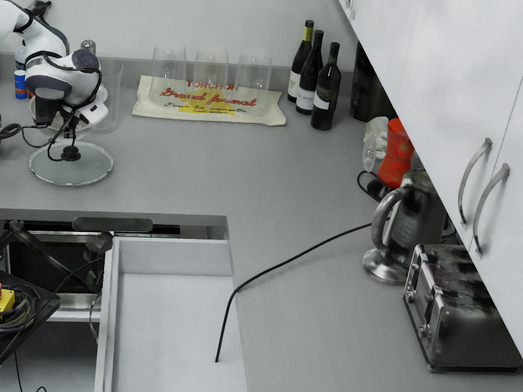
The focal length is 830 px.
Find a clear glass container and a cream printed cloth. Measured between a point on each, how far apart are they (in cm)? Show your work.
Clear glass container: at (171, 87), depth: about 278.7 cm
Cream printed cloth: at (226, 114), depth: about 281.5 cm
Offset across the image: about 20.8 cm
Depth offset = 281.5 - 278.7 = 2.8 cm
Straight-line distance = sqrt(offset across the image^2 + depth offset^2) = sqrt(20.8^2 + 2.8^2) = 21.0 cm
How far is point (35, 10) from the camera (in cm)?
272.7
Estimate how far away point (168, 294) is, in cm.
231.1
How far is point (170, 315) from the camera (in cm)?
224.0
